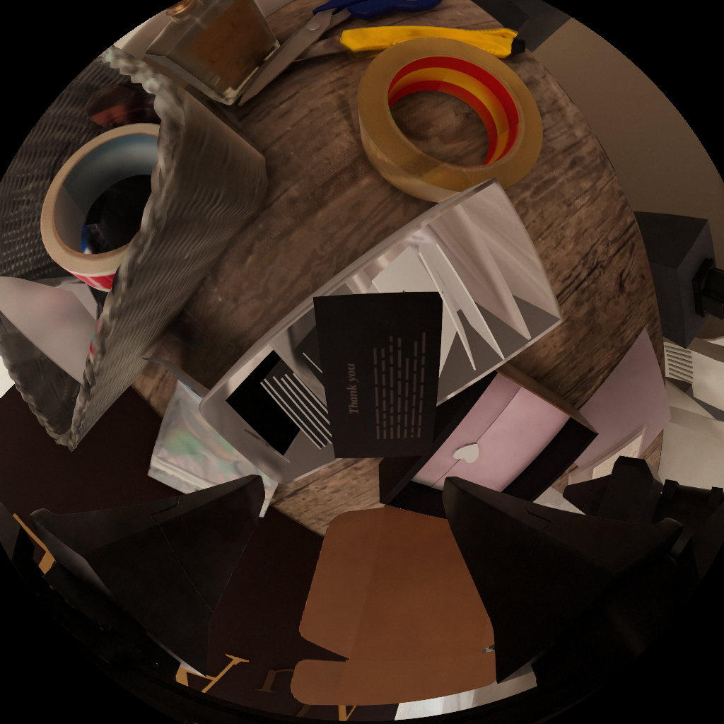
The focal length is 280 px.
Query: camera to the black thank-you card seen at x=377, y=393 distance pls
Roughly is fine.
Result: 13 cm.
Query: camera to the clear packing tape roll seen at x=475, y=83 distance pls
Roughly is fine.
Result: 10 cm.
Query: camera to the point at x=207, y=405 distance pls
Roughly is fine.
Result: 15 cm.
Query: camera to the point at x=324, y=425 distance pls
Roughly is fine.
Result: 16 cm.
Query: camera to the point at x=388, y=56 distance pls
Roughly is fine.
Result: 9 cm.
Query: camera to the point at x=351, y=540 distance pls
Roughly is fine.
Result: 20 cm.
